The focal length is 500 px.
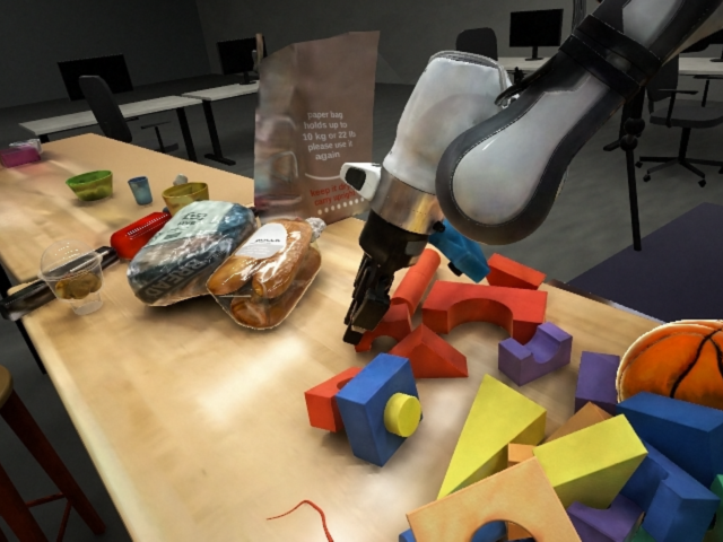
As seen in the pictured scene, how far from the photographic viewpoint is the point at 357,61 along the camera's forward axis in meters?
0.956

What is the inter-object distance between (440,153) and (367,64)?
563 millimetres

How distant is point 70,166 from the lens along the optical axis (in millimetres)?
1729

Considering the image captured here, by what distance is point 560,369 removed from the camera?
0.567 metres

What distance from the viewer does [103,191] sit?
1341 mm

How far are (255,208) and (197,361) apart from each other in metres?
0.434

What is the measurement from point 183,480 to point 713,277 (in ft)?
3.066

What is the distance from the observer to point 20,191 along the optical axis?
151.0 cm

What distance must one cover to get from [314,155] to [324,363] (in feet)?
1.559

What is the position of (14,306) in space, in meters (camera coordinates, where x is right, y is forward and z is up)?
(-0.552, 0.804, -0.057)

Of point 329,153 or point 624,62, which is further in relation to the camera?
point 329,153

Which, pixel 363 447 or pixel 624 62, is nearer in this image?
pixel 624 62

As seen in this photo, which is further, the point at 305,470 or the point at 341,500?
the point at 305,470

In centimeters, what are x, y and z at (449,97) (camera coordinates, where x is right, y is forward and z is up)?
(8.2, 46.6, 16.2)

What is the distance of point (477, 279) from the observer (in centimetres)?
53.9

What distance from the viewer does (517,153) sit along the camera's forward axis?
0.377 metres

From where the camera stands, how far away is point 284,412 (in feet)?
1.826
